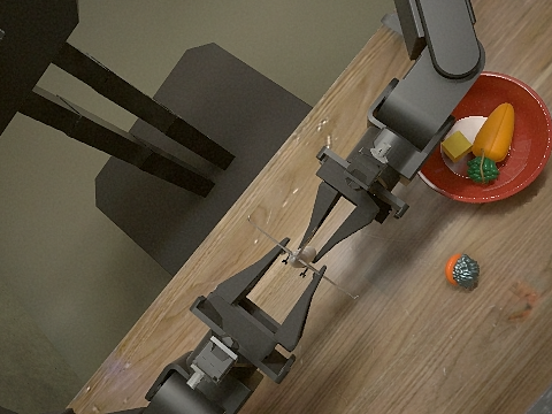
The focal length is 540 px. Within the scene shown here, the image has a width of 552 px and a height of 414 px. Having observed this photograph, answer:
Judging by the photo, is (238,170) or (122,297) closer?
(238,170)

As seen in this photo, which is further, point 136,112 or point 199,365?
point 136,112

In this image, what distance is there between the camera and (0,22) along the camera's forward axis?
575mm

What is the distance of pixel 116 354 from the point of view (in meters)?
0.813

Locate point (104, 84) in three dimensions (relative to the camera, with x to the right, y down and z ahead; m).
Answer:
(-0.304, -0.216, 0.934)

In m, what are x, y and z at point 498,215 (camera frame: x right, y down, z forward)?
(0.280, 0.011, 0.690)

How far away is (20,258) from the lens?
77.14 inches

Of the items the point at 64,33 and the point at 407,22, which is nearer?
the point at 407,22

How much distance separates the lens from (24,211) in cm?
198.9

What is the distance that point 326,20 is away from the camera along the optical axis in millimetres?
1757

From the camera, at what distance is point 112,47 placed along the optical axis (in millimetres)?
1994

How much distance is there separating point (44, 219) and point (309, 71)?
1.105 metres

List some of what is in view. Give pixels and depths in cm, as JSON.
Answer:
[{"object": "yellow block", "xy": [457, 144], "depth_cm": 68.8}, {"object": "orange toy vegetable", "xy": [489, 147], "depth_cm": 66.3}, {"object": "grey toy plane", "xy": [296, 260], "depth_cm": 44.6}]

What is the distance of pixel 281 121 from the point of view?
57.90 inches

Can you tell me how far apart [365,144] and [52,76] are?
6.088ft

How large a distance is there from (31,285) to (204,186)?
2.986 feet

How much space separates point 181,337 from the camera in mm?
787

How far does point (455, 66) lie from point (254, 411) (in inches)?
20.13
